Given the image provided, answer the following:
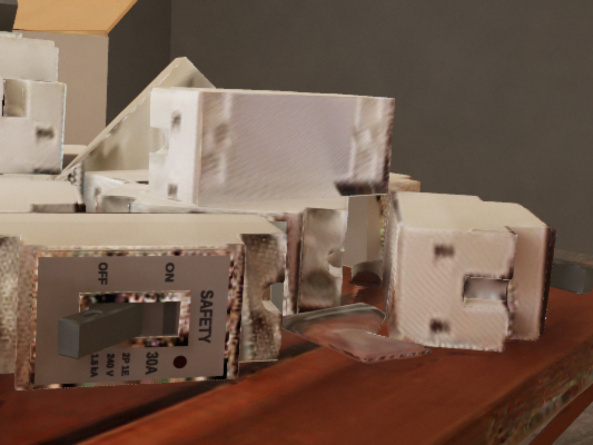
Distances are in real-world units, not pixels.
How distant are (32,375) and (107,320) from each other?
0.93 inches

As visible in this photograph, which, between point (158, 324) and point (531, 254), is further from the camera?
point (531, 254)

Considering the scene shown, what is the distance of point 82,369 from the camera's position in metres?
0.195

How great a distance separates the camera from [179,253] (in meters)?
0.196

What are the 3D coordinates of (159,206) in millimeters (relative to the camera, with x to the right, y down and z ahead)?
(-41, -5, 253)

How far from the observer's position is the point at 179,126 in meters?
0.262

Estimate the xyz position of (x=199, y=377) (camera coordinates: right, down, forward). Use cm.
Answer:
(-2.3, 3.7, 20.4)

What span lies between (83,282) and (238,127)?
8.6 cm

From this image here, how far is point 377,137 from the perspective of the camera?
0.295m

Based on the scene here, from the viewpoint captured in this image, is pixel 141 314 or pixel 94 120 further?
pixel 94 120

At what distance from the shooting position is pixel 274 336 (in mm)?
222

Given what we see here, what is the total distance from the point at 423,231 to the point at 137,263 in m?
0.084

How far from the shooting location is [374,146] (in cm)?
29.5

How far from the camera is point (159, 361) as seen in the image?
200 millimetres

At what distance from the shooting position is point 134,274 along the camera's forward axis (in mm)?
194

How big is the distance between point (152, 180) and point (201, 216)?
0.046m
